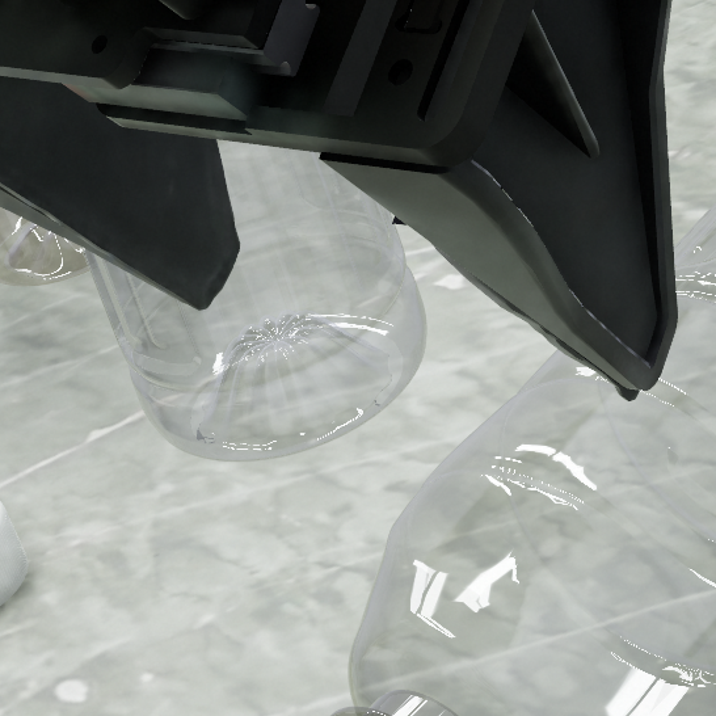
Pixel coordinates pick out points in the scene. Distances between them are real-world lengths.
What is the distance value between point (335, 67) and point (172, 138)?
0.107 meters

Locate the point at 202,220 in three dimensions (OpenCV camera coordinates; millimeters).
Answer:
(-24, -21, 448)

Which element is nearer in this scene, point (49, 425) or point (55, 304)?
point (49, 425)

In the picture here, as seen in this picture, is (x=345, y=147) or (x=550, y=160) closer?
(x=345, y=147)

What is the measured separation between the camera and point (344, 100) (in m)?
0.334

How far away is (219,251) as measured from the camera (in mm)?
452

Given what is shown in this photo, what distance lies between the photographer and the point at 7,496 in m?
0.619

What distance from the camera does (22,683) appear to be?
21.94 inches

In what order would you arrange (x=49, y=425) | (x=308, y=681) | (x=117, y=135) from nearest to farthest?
(x=117, y=135), (x=308, y=681), (x=49, y=425)

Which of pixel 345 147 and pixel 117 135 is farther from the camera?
pixel 117 135

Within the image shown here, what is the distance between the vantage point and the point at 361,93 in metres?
0.333

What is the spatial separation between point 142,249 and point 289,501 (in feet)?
0.499

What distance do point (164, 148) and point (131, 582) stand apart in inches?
6.17

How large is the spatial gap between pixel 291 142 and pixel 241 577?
0.782 feet

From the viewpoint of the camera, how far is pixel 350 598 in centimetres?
54.9

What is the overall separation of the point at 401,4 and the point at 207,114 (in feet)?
0.096

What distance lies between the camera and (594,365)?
388 millimetres

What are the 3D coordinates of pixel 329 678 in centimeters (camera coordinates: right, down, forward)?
(-0.5, 5.9, 52.9)

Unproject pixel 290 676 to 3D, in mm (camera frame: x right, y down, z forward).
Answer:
(-12, 59, 534)

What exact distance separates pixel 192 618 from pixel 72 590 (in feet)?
0.108

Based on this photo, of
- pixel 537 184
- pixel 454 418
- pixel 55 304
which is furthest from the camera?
pixel 55 304

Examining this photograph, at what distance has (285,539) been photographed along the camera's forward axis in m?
0.573

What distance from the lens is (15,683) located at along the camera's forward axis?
1.831 feet
